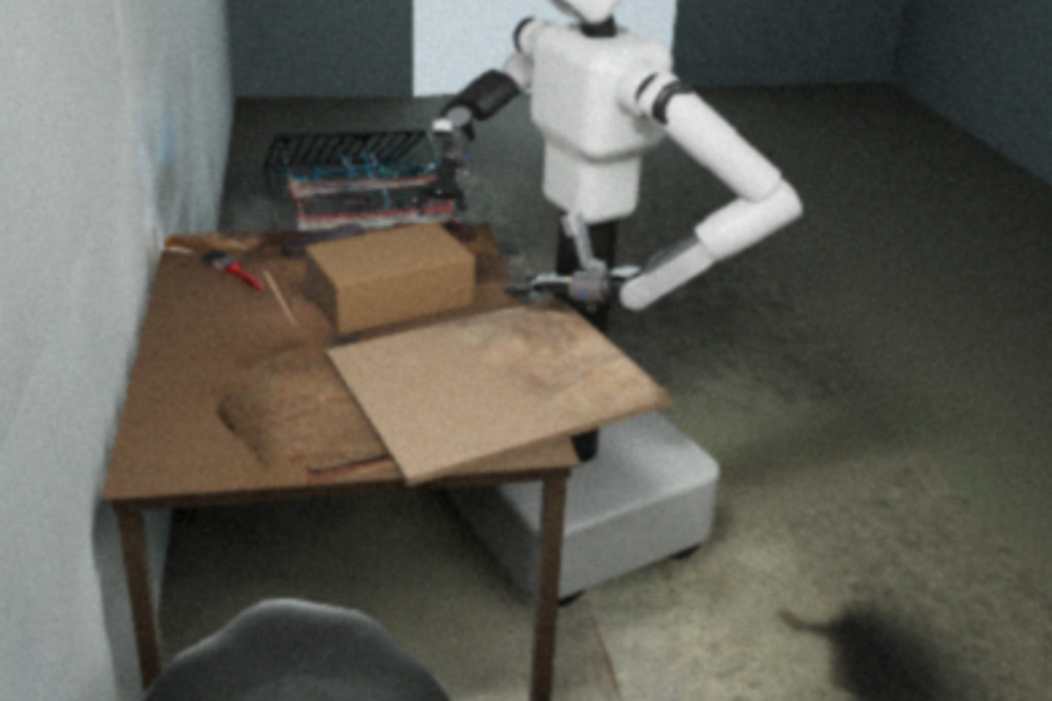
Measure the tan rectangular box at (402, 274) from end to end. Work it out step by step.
Physical size ≈ 35.9 cm
Edge pixels: (309, 293), (474, 260)
Apparent size = √((474 − 309)² + (293 − 260)²) = 168 px
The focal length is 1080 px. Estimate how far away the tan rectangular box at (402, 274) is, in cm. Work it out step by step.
Distance = focal length × physical size ÷ apparent size = 1080 × 35.9 ÷ 168 = 230.8 cm
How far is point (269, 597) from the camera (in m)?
2.513
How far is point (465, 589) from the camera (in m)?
2.541
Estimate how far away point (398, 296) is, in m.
2.230
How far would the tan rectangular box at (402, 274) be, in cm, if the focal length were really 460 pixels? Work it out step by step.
Distance = focal length × physical size ÷ apparent size = 460 × 35.9 ÷ 168 = 98.3 cm
